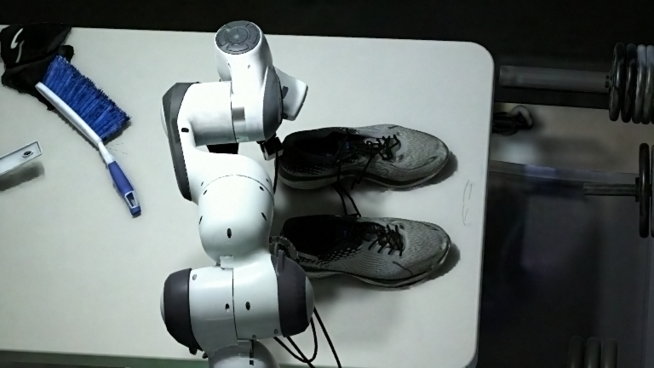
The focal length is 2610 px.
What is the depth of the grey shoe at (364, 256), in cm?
452.7
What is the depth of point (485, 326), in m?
4.937
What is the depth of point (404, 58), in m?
4.498
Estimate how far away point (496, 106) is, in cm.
541.0
